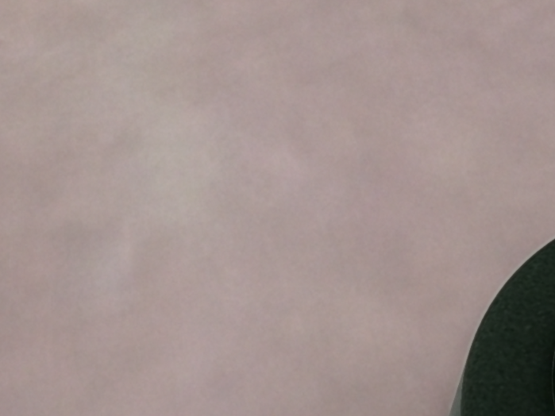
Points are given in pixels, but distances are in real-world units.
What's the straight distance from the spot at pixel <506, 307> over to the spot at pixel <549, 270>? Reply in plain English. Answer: The estimated distance from the spot at pixel <549, 270> to the spot at pixel <506, 307> is 1.1 cm.
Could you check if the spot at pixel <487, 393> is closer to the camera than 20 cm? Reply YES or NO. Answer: YES.
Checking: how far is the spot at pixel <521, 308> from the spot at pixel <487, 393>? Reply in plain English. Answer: The vector from the spot at pixel <521, 308> to the spot at pixel <487, 393> has a length of 1.7 cm.
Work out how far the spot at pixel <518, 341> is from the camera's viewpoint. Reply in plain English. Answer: The distance between the lens and the spot at pixel <518, 341> is 14.5 cm.
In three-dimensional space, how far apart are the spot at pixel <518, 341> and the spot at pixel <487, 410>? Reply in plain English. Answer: The distance from the spot at pixel <518, 341> to the spot at pixel <487, 410> is 1.3 cm.
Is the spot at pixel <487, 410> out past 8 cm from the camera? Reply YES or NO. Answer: YES.
